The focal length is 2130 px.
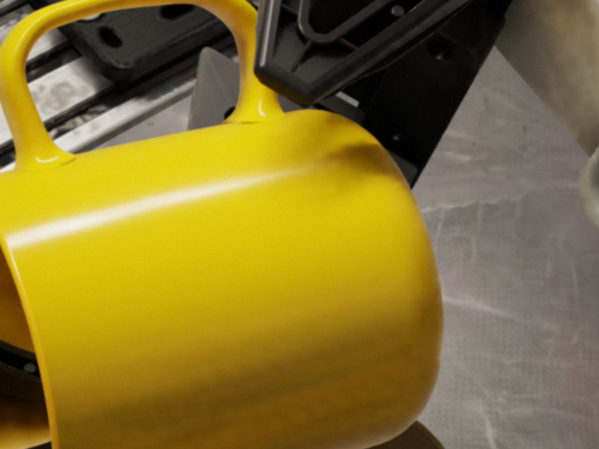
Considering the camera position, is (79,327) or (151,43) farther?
(151,43)

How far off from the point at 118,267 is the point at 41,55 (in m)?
0.481

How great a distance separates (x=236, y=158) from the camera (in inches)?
18.54

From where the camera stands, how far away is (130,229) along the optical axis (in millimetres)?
452

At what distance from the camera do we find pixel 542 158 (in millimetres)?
942

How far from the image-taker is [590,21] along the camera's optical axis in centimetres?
53.6

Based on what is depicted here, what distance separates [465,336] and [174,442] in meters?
0.432

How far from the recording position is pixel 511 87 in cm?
96.3

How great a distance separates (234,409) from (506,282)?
1.482 feet

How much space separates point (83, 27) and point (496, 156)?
0.621ft

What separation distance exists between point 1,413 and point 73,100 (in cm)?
40.6

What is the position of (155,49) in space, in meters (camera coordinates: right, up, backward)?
(-0.061, 0.074, -0.901)

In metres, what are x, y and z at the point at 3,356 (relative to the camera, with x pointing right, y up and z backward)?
(-0.070, -0.031, -0.505)

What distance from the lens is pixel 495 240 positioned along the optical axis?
909 mm

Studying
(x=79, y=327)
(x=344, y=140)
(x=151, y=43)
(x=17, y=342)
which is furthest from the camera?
(x=151, y=43)

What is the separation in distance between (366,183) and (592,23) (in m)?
0.096

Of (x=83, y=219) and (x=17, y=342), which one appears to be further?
(x=17, y=342)

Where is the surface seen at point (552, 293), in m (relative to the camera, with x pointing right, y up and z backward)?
(0.107, -0.029, -0.898)

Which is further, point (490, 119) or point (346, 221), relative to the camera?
point (490, 119)

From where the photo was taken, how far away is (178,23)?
912 millimetres

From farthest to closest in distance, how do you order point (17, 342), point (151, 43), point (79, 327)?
1. point (151, 43)
2. point (17, 342)
3. point (79, 327)

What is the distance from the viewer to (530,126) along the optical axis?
0.952 m

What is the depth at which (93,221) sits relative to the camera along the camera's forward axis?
452 millimetres
